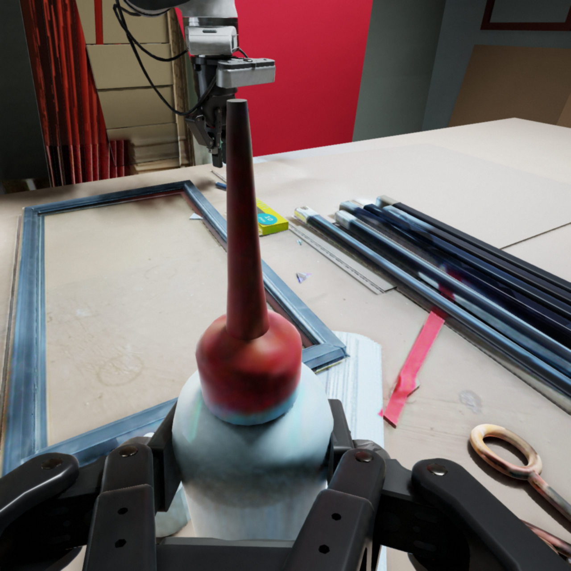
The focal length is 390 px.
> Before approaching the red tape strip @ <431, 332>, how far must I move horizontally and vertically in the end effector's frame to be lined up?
You'd move 15.8 cm right and 3.0 cm down.
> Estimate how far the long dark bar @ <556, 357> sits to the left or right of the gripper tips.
About 25.5 cm right.
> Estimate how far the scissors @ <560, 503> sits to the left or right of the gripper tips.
About 18.9 cm right.
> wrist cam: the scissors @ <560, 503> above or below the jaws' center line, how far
That's 10.1 cm down, gripper frame.
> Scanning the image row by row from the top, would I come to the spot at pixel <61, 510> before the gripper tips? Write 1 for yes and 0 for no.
0.
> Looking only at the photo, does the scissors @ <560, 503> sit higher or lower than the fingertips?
In the photo, the scissors @ <560, 503> appears lower than the fingertips.
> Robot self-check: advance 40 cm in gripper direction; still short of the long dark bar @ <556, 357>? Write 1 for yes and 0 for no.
0
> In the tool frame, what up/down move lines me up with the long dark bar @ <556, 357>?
Go 3.9 cm down.
